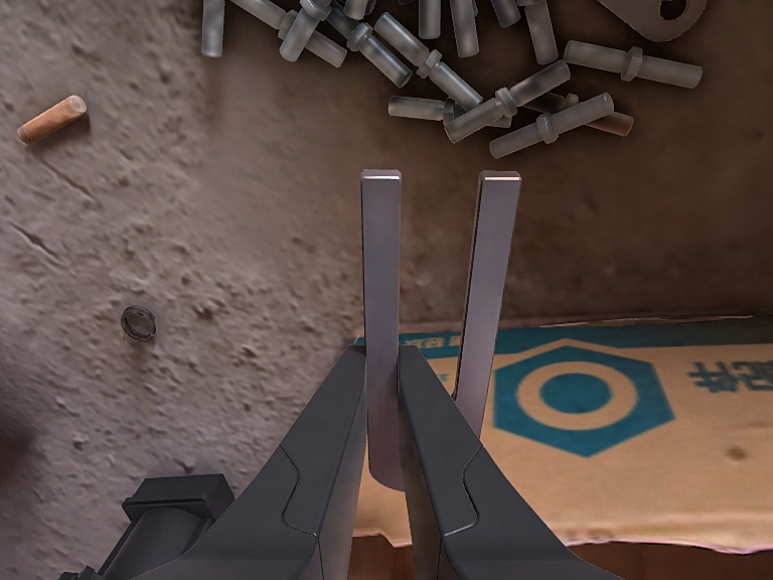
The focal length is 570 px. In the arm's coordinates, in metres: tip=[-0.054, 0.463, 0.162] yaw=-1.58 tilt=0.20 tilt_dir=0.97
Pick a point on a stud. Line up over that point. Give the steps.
Stud: at (533, 12)
Where the gripper would land: (439, 164)
Error right in the picture ≈ 0.033 m
Error up in the picture ≈ 0.062 m
Picture right, in the arm's axes = (cos(yaw), sin(yaw)) = (cos(-1.58), sin(-1.58)) = (-0.009, -1.000)
Picture up, in the arm's axes = (-sin(yaw), cos(yaw)) = (1.000, -0.009)
Move = error right × picture right + error up × picture up = 0.033 × (-0.009, -1.000) + 0.062 × (1.000, -0.009) = (0.062, -0.034) m
Target = tip + move = (-0.054, 0.463) + (0.062, -0.034) = (0.008, 0.429) m
Length of the move = √(0.062² + (-0.034)²) = 0.071 m
Lined up before the move (within 0.02 m)? 0.071 ≥ 0.02, so no
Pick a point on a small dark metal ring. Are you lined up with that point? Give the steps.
Small dark metal ring: at (133, 335)
Where the gripper would land: (439, 164)
Error right in the picture ≈ -0.172 m
Error up in the picture ≈ -0.108 m
Picture right, in the arm's axes = (cos(yaw), sin(yaw)) = (cos(-1.58), sin(-1.58)) = (-0.009, -1.000)
Picture up, in the arm's axes = (-sin(yaw), cos(yaw)) = (1.000, -0.009)
Move = error right × picture right + error up × picture up = -0.172 × (-0.009, -1.000) + (-0.108) × (1.000, -0.009) = (-0.106, 0.173) m
Target = tip + move = (-0.054, 0.463) + (-0.106, 0.173) = (-0.160, 0.636) m
Length of the move = √((-0.106)² + 0.173²) = 0.203 m
Lined up (within 0.02 m)? 0.203 ≥ 0.02, so no
